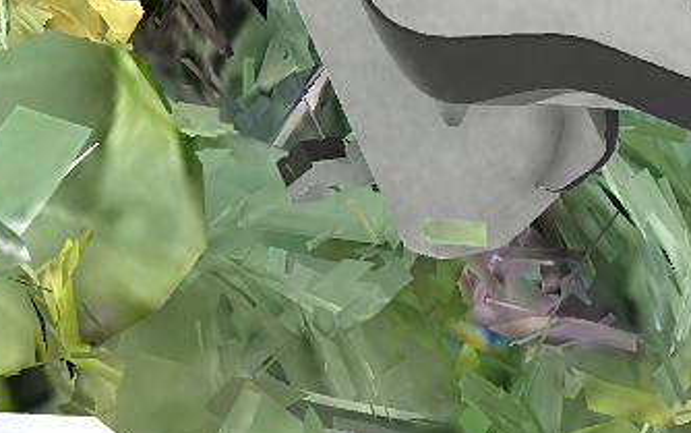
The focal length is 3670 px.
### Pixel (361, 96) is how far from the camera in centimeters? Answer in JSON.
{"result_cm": 113.0}

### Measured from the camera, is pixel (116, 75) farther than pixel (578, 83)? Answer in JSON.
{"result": true}

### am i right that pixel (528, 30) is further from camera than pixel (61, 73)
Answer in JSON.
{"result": false}

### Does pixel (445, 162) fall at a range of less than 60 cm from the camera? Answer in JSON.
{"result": false}

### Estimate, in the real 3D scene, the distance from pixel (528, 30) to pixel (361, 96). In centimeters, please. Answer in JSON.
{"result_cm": 22.1}

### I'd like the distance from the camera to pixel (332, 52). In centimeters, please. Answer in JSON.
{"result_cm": 113.7}

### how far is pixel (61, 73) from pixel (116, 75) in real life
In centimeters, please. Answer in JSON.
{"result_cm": 1.9}

